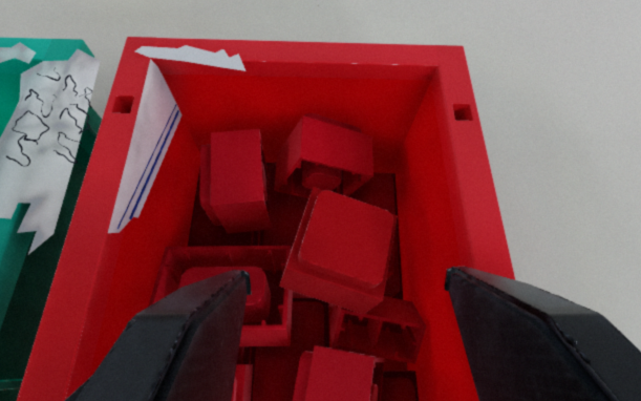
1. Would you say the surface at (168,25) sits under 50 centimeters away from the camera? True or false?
True
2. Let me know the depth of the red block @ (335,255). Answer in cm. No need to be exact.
11 centimeters
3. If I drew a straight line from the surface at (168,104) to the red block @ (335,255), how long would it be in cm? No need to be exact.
8 centimeters
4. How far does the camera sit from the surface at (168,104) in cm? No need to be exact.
13 centimeters
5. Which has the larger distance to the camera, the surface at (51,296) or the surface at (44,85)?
The surface at (44,85)
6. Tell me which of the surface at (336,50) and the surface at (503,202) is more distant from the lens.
The surface at (503,202)
